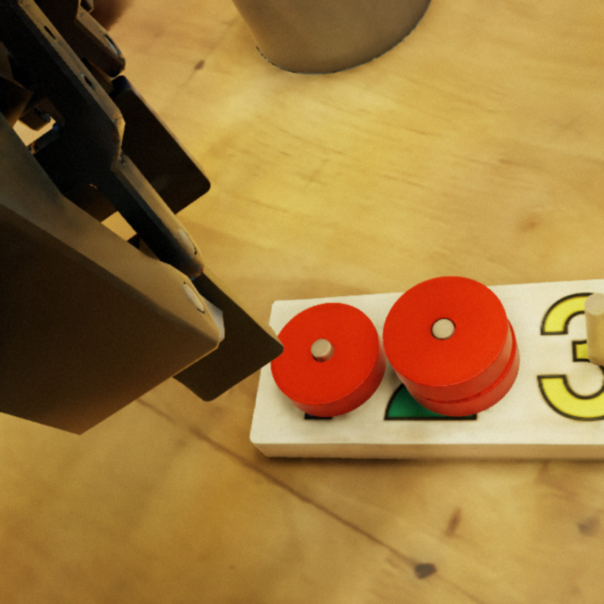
Q: What's the z-distance of the red ring near 478,403 from the camera?
A: 0.227 meters
Q: Report the depth value at the surface at 307,161.
A: 0.326 meters
Q: am i right that the surface at 469,165 is further from camera than the surface at 23,397
A: yep
Q: Estimate the camera's range to the surface at 591,568.
A: 0.213 meters
Q: Let me know the depth of the surface at 349,202.
A: 0.307 meters
Q: quick q: the surface at 545,216 under 0.2 meters from the cam?
A: nope
Q: From the viewpoint of this shot, is the surface at 411,104 under 0.2 meters away?
A: nope
Q: Please give distance of the surface at 411,104 from the surface at 545,216.
A: 0.081 meters
